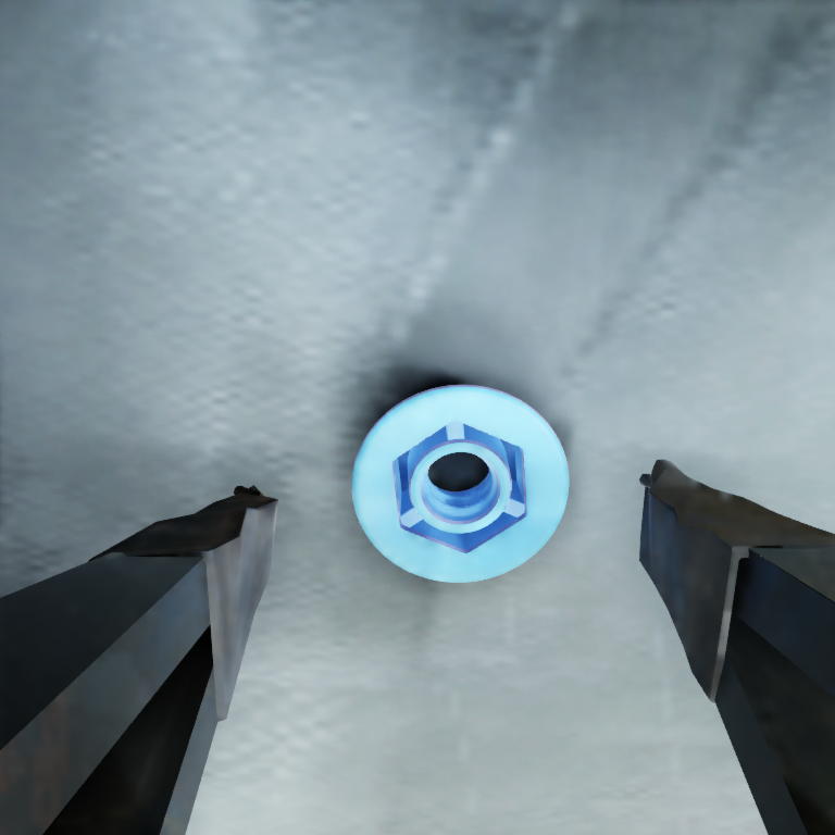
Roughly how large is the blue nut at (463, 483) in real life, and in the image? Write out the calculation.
True size ~ 3.4 cm
Opposite edges: (351, 483), (568, 483)
Size in pixels = 568 - 351 = 217 px
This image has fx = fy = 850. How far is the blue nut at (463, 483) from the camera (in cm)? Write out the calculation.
Depth = focal length * true size / size in pixels = 850 * 3.4 / 217 = 13.3 cm
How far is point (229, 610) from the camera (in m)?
0.105
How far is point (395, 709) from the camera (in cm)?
16.6
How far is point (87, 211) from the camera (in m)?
0.130
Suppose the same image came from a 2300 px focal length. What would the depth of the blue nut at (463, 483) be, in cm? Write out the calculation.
Depth = focal length * true size / size in pixels = 2300 * 3.4 / 217 = 36.0 cm
